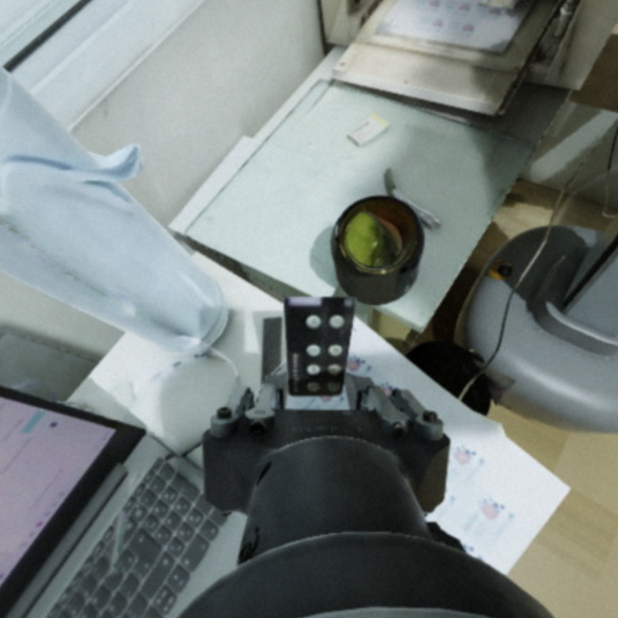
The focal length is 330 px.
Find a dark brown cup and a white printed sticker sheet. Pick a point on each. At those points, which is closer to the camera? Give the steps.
Dark brown cup: at (390, 261), depth ≈ 32.2 cm
White printed sticker sheet: at (452, 10), depth ≈ 52.4 cm
Depths: 32.2 < 52.4
Answer: dark brown cup
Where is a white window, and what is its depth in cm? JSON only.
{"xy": [72, 82], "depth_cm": 34.6}
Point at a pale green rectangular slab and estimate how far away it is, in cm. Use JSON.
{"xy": [310, 175], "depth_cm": 50.1}
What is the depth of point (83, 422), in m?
0.332
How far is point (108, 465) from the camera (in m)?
0.366
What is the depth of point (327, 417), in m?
0.137
